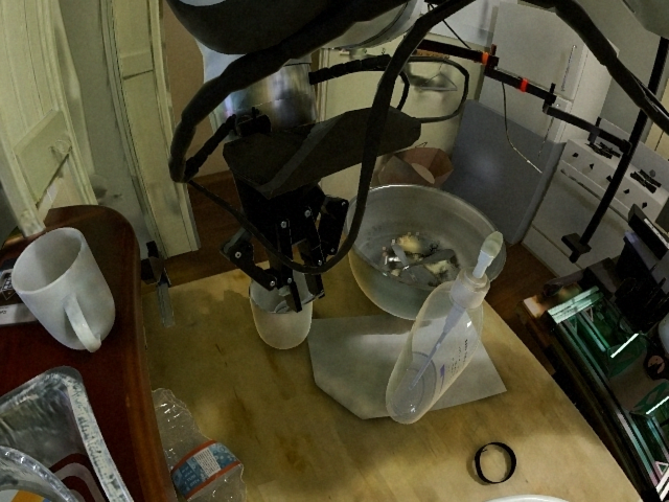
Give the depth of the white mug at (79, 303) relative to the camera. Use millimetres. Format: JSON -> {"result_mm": 205}
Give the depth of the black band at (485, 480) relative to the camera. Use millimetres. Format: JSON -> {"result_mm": 299}
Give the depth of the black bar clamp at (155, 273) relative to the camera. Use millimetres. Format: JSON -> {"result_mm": 414}
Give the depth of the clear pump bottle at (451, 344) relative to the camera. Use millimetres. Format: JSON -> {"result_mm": 252}
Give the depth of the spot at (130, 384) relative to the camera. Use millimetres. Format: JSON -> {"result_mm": 227}
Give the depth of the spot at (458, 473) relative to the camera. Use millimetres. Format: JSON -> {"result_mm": 316}
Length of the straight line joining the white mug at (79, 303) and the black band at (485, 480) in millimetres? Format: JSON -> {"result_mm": 482}
